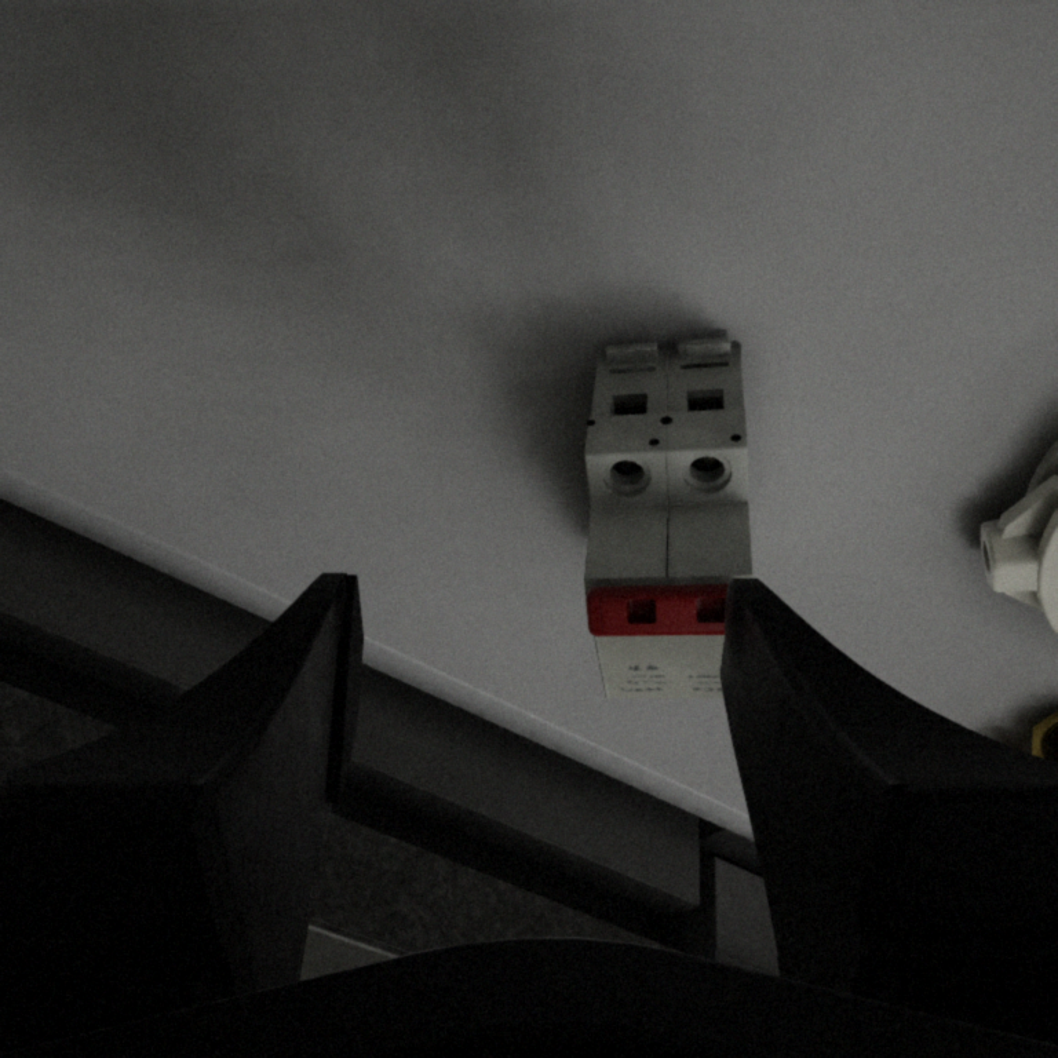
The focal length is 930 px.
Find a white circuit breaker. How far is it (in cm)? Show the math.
Position in the image: (657, 478)
Edge pixels: (668, 350), (668, 698)
Apparent size = 698 - 350 = 348 px
Physical size ~ 8.0 cm
Depth = focal length * physical size / apparent size = 930 * 8.0 / 348 = 21.4 cm
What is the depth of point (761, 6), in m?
0.166
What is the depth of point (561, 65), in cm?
17.8
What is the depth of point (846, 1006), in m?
0.072
